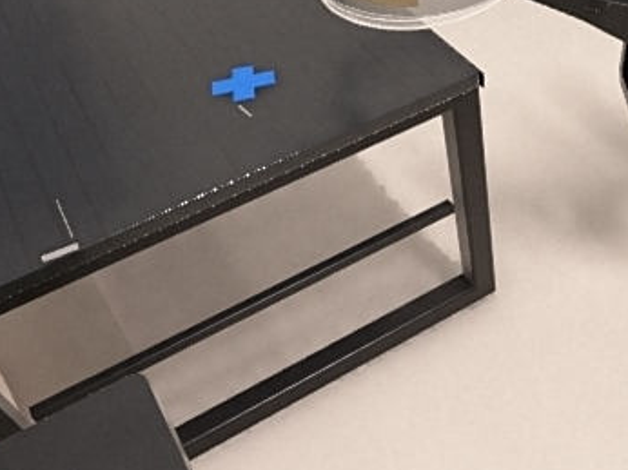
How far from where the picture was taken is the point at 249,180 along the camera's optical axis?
0.982 ft

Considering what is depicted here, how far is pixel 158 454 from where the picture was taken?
0.207 m

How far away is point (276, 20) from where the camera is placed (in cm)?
36.9

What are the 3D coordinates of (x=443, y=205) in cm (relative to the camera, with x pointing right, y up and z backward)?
(6.3, 1.4, -36.8)

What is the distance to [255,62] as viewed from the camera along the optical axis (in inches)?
13.71

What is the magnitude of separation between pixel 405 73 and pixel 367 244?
0.082m

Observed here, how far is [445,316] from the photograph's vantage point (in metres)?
0.414

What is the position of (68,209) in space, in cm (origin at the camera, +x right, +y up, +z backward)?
(-8.7, 0.9, -30.3)

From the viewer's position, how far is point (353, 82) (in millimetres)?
326

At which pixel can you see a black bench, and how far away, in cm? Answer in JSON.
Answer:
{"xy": [28, 113], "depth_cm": 35.0}

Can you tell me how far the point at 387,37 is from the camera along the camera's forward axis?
34.5 cm

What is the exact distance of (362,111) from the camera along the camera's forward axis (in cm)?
31.2
